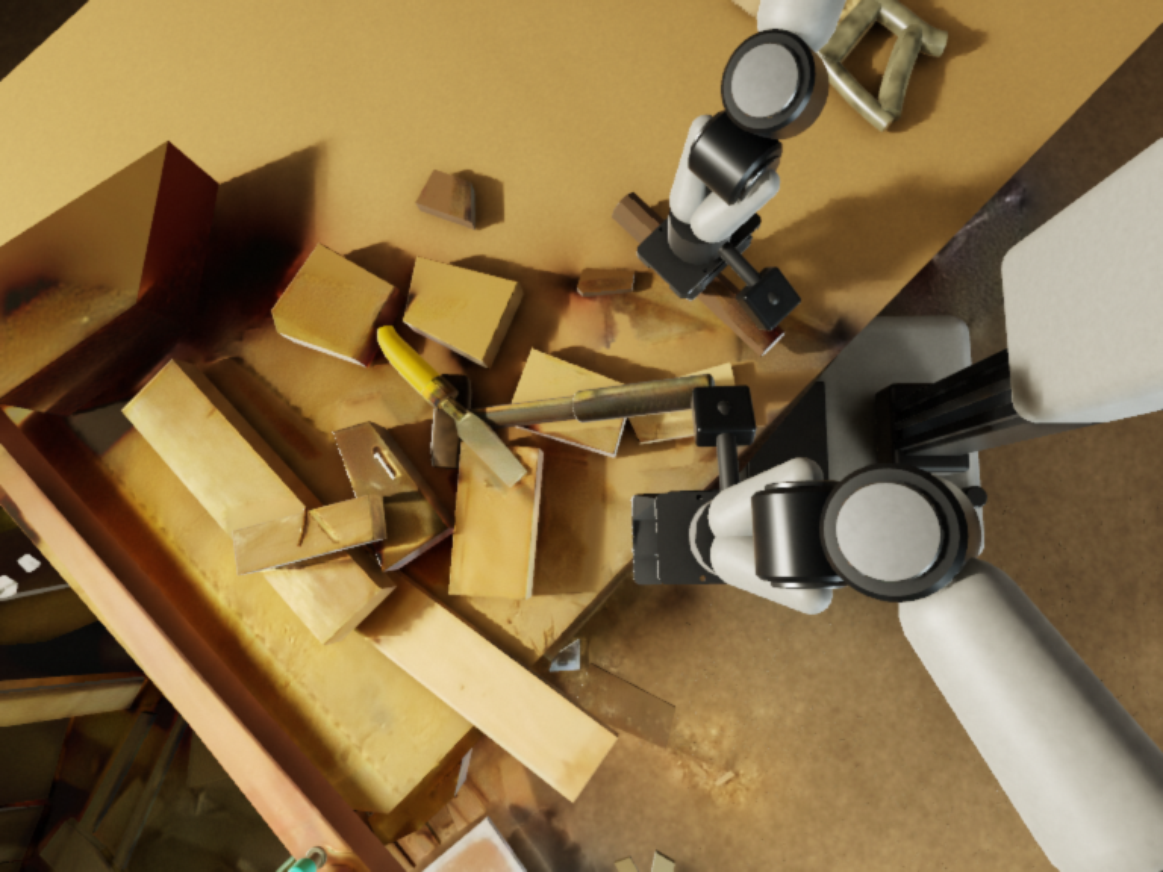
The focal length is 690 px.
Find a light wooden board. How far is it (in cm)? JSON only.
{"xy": [536, 703], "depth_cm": 68.3}
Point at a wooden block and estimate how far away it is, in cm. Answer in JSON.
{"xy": [492, 560], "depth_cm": 67.9}
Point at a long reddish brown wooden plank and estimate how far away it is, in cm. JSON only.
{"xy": [262, 759], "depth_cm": 66.5}
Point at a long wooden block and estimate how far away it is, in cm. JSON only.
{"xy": [220, 448], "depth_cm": 71.1}
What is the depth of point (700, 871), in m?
1.383
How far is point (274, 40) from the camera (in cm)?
82.4
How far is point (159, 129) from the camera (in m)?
0.817
